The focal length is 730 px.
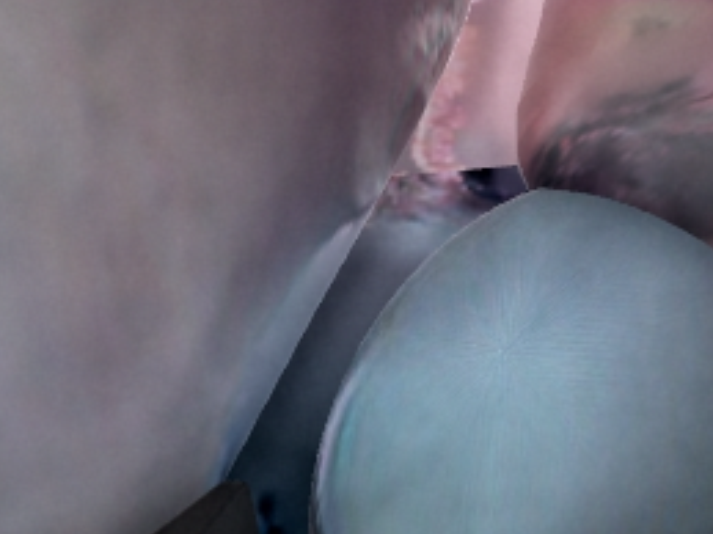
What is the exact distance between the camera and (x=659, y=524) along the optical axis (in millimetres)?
72

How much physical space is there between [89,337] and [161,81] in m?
0.022

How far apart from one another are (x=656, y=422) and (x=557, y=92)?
1.63 inches

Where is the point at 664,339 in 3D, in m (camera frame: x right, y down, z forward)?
(0.035, 0.008, 0.079)

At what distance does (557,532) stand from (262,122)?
51 millimetres

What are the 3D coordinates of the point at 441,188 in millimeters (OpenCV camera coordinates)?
(13, -12, 111)

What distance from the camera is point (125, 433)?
7.2cm

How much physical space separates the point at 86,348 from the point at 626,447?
0.175ft

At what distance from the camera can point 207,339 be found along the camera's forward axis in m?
0.080

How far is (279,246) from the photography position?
0.271 feet

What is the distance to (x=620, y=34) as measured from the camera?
0.084m

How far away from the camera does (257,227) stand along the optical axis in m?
0.079

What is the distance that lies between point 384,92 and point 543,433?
4.1 centimetres

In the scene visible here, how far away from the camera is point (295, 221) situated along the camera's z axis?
82mm

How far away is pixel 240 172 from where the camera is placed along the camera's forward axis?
7.4 cm

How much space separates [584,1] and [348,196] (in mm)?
37

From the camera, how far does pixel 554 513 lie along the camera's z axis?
0.073m

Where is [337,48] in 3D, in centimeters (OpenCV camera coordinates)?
(-0.1, -2.2, 7.7)
